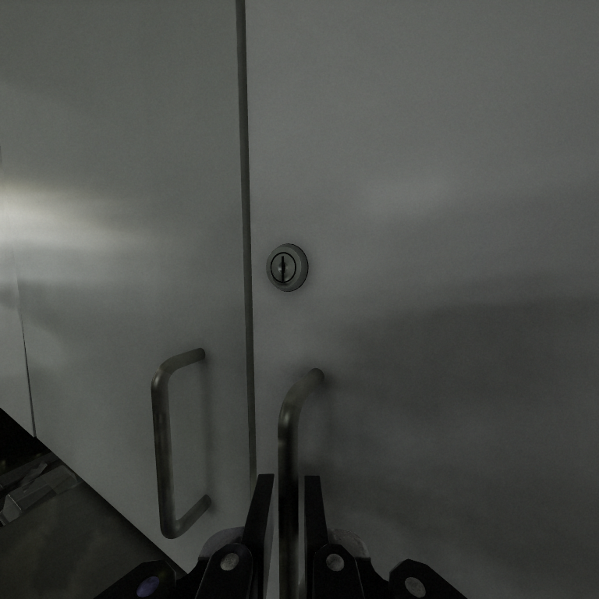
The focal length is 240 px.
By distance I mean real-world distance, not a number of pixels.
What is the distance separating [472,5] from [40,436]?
22.00 inches

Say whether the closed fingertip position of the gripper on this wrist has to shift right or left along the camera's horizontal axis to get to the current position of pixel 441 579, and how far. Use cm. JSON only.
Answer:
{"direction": "right", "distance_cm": 3.9}

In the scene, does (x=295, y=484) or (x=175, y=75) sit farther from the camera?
(x=175, y=75)

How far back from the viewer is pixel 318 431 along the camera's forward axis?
115mm

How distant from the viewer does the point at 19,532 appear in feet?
0.709

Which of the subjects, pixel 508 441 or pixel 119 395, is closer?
pixel 508 441

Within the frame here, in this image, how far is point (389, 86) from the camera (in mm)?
88

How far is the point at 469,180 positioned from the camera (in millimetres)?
79

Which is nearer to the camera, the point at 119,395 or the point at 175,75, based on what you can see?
the point at 175,75

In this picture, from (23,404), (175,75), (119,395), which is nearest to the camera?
(175,75)

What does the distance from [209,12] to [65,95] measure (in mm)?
177

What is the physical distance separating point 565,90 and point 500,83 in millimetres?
17

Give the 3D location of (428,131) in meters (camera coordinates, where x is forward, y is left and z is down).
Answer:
(0.083, -0.046, -0.059)

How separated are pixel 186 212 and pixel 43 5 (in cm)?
26.7

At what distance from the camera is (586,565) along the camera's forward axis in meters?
0.073

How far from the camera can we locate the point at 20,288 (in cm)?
30.7

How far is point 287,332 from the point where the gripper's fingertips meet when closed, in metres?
0.073

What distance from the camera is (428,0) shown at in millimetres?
80

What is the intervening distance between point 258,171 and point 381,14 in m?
0.073

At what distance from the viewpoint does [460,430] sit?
86 mm

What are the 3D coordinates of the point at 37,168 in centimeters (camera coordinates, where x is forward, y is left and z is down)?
(24.6, 27.5, -13.8)

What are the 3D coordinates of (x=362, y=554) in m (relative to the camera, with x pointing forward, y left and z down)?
(0.070, -0.019, 0.076)

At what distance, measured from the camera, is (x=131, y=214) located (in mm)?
172

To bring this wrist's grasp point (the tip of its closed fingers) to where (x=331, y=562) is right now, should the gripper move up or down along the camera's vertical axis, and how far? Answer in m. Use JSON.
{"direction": "up", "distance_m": 0.019}

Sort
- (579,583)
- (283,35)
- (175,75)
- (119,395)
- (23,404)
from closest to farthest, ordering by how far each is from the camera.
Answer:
(579,583), (283,35), (175,75), (119,395), (23,404)

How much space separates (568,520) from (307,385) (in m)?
0.092

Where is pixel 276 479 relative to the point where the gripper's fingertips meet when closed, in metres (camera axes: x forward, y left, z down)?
(0.025, 0.008, 0.011)
